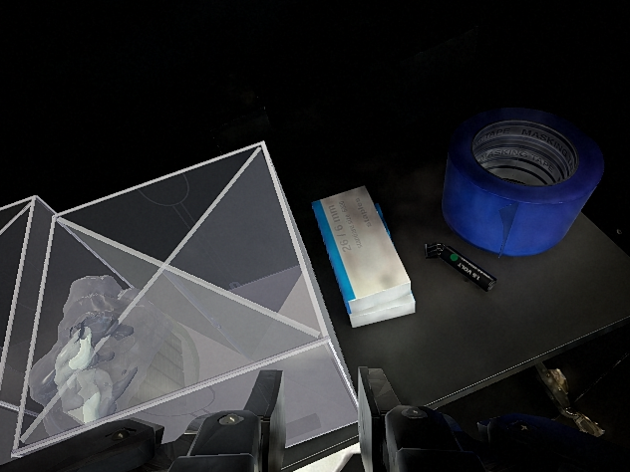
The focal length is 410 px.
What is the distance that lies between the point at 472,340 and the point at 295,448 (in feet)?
0.52

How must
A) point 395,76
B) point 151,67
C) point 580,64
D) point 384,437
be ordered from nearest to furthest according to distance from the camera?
point 384,437 → point 580,64 → point 395,76 → point 151,67

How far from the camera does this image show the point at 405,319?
34.3 cm

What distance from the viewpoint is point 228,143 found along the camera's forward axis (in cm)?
50.2

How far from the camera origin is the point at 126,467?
2.71 inches

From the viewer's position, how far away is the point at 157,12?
560 millimetres

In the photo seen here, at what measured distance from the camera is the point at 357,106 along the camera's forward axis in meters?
0.53

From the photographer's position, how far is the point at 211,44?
614mm

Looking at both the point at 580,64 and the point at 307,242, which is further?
the point at 307,242

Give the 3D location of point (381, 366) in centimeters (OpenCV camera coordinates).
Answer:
(5.2, 10.4, 32.4)

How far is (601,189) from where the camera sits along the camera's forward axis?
0.34 meters

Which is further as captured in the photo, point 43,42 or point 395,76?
point 43,42

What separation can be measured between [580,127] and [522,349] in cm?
18.6

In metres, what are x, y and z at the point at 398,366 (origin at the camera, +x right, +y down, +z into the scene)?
(0.065, 0.103, 0.321)

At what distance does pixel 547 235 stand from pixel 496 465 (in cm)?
30.3

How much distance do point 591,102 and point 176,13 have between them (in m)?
0.52

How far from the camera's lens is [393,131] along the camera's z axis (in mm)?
476
